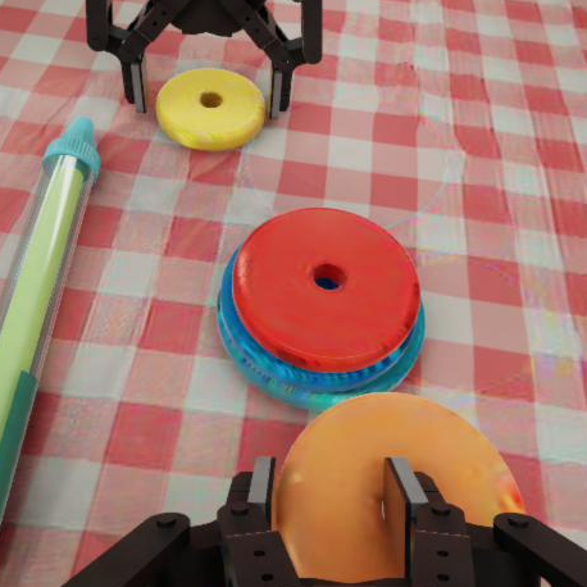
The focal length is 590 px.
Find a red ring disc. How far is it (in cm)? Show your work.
Pixel: (355, 337)
Edges: (232, 289), (420, 289)
Size in the image = 420 - 232 = 188 px
Actual size ≈ 9.7 cm
Distance from the camera = focal length · actual size / size in the image = 590 · 9.7 / 188 = 30.4 cm
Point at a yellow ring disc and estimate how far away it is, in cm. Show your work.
Pixel: (203, 114)
Edges: (156, 109), (265, 109)
Size in the image = 265 - 156 = 109 px
Actual size ≈ 7.6 cm
Distance from the camera = focal length · actual size / size in the image = 590 · 7.6 / 109 = 41.1 cm
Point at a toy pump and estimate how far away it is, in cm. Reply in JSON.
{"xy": [35, 299], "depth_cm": 29.7}
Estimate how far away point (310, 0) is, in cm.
35.6
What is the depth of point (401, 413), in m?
0.218
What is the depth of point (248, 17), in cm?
36.3
